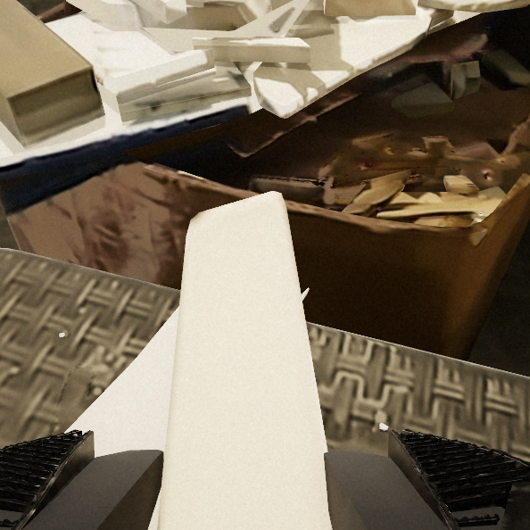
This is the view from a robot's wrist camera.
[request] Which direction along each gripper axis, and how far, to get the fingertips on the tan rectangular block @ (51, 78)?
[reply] 4.3in to the left, 6.1in up, 6.5in forward
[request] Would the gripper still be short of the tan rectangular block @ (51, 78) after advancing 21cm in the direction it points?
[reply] nope
